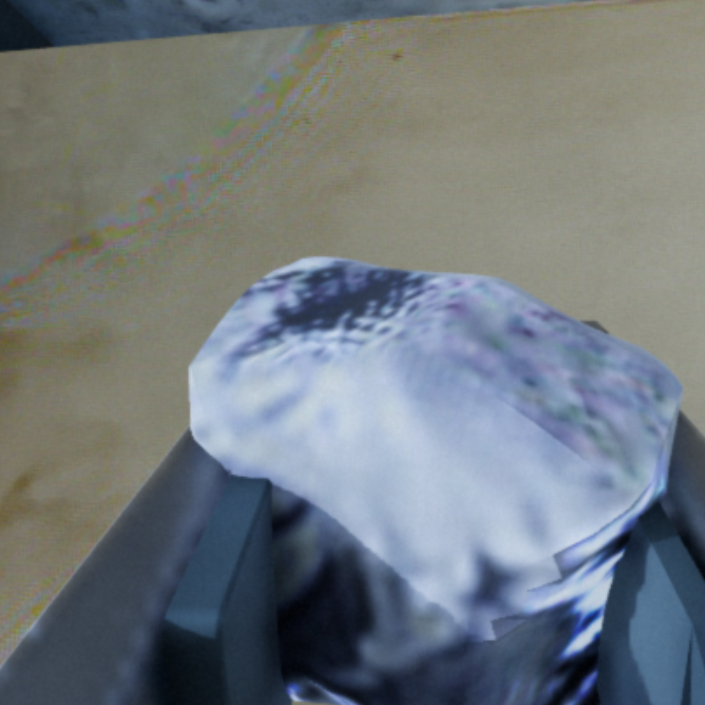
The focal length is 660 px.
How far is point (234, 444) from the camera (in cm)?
4.7
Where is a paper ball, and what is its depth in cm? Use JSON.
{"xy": [470, 452], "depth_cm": 4.3}
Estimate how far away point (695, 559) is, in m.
0.04
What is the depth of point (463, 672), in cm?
4.2
